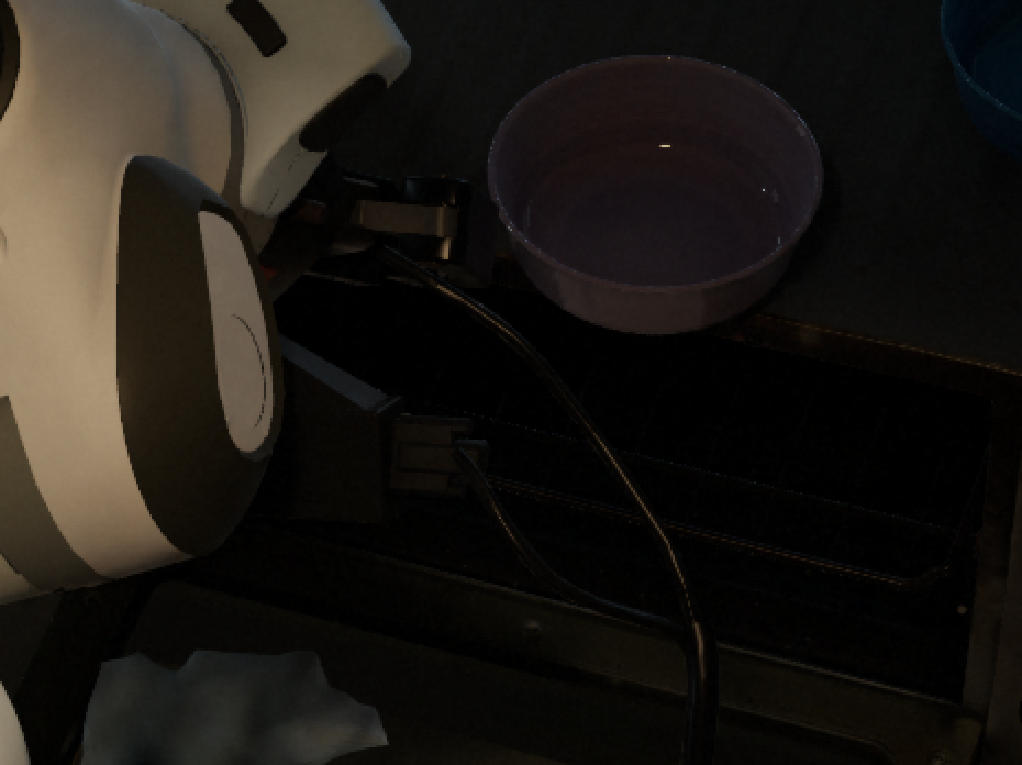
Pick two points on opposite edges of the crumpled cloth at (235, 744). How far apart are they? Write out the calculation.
Real size ≈ 11.4 cm
Opposite edges: (81, 744), (388, 744)
Size in the image = 388 - 81 = 307 px
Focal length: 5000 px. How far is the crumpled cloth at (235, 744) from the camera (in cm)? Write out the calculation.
Depth = focal length × real size / size in the image = 5000 × 11.4 / 307 = 185.7 cm
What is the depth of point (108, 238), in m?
1.368
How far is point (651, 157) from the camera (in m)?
1.785
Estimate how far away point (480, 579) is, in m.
1.899
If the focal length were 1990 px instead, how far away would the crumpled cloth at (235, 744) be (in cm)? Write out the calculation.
Depth = focal length × real size / size in the image = 1990 × 11.4 / 307 = 73.9 cm
